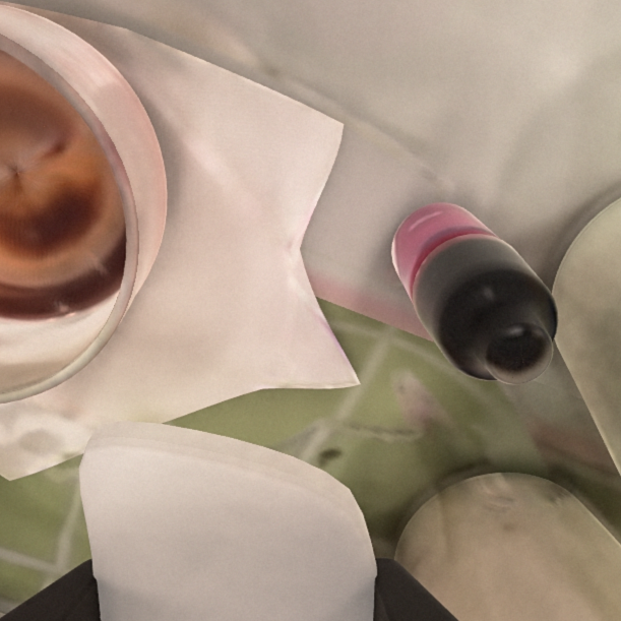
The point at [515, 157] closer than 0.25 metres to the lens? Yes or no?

Yes.

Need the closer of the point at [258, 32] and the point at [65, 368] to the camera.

The point at [65, 368].

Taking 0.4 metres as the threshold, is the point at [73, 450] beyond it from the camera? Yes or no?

No.

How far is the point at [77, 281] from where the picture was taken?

0.157 metres.

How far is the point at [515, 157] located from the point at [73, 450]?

0.122 metres.

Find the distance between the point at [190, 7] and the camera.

0.149 metres.

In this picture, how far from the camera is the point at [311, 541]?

0.068 metres.

